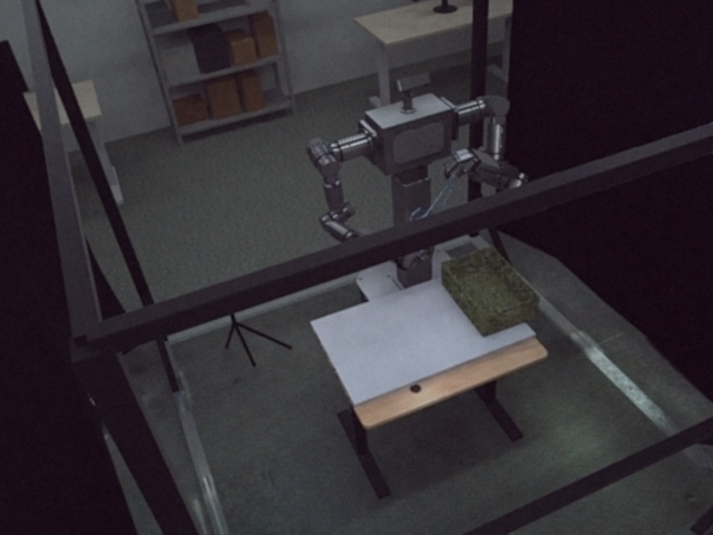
Query: Out of the point at [291, 256] and the green woven basket at pixel [497, 324], which one is the farther away?
Result: the point at [291, 256]
Query: What's the difference between how far the point at [290, 451] is and how far the point at [23, 294] is from the camera (metres)?
Result: 0.74 m
Query: What's the z-distance of the point at [402, 85] from the camera (metres)?
Result: 2.58 m
